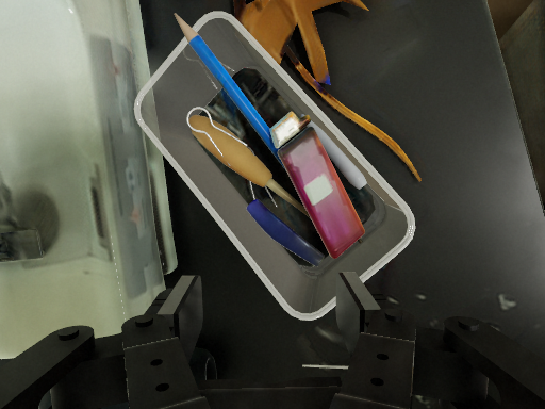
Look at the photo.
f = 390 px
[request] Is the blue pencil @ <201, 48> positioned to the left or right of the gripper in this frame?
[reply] Easy: left.
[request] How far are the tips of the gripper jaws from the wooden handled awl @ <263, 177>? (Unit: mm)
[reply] About 94 mm.
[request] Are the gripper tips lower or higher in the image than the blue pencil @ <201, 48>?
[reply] The gripper tips are lower in the image.
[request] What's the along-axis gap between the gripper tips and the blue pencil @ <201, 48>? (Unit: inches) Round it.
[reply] Still 3 in.
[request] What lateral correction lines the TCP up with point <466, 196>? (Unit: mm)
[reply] Approximately 117 mm to the right.
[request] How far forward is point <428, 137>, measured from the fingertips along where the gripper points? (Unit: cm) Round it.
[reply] Still 9 cm.
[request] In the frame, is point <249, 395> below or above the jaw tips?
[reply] In the frame, point <249, 395> is below the jaw tips.
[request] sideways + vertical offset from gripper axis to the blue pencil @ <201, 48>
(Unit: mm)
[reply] It's 35 mm to the left and 109 mm up.
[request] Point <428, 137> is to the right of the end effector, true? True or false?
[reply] true
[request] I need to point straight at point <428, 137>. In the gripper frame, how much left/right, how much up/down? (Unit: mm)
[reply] Aligning the claw with point <428, 137> in gripper coordinates takes 96 mm to the right and 63 mm up.
